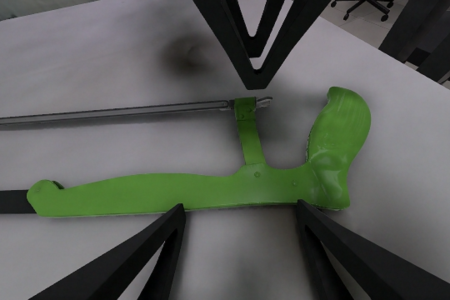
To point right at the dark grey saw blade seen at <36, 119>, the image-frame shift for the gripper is up.
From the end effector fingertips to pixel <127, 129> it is 0.142 m.
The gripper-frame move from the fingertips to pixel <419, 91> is 0.186 m right, 0.062 m up and 0.101 m forward.
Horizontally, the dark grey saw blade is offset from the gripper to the left.
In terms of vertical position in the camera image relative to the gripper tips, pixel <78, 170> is further up.
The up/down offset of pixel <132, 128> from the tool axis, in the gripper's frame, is 0.028 m up.
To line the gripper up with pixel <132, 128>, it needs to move 0.110 m left.
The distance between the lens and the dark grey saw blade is 0.173 m.
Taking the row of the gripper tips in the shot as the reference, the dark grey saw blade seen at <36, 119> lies above it.
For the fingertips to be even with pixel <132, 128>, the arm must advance 0.081 m.
